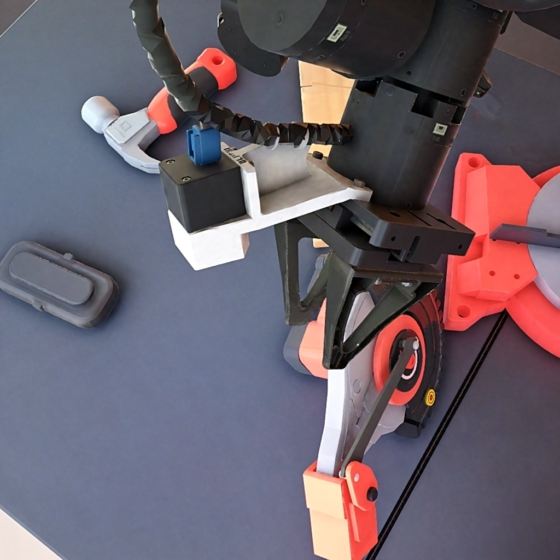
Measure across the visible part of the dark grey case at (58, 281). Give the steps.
True size ≈ 5.5 cm
Endpoints: (42, 311), (73, 255)
Apparent size = √((73 − 42)² + (311 − 255)²) = 64 px
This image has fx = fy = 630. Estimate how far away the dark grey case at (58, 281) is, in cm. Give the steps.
Depth = focal length × true size / apparent size = 630 × 5.5 / 64 = 54.1 cm
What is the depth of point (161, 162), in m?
0.283
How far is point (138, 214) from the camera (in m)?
0.593
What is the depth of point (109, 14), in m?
0.694
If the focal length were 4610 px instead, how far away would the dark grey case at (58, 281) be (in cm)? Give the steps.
Depth = focal length × true size / apparent size = 4610 × 5.5 / 64 = 396.2 cm
